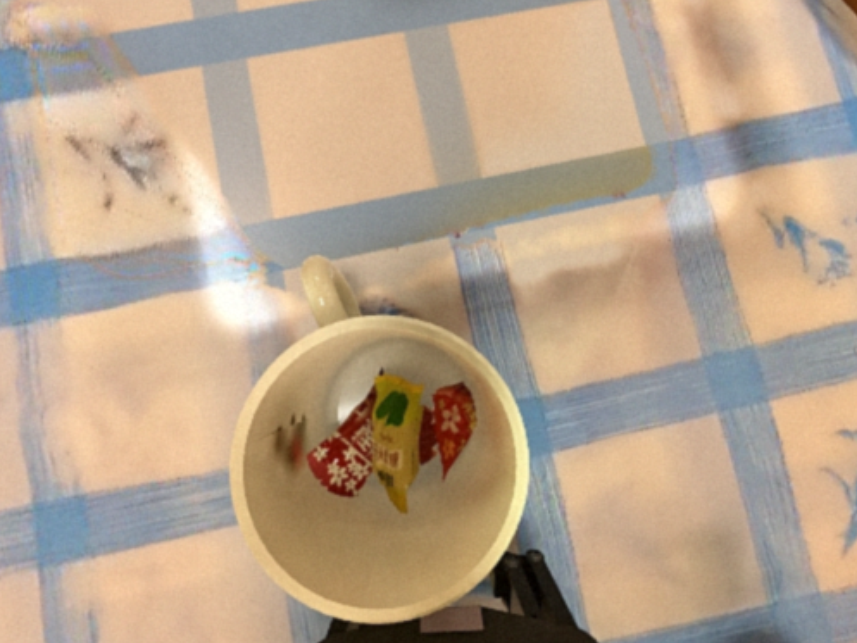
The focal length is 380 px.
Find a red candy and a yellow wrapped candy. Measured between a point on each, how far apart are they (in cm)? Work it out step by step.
Red candy: at (459, 405), depth ≈ 15.9 cm
Yellow wrapped candy: at (390, 404), depth ≈ 15.5 cm
Difference across the image ≈ 2.8 cm
Depth difference = 15.9 − 15.5 = 0.4 cm
Total distance = √(difference across the image² + depth difference²) = √(2.8² + 0.4²) = 2.8 cm
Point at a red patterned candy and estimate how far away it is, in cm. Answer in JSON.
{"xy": [347, 473], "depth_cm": 15.6}
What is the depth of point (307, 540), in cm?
11.7
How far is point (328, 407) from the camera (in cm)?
18.0
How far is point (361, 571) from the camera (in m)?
0.115
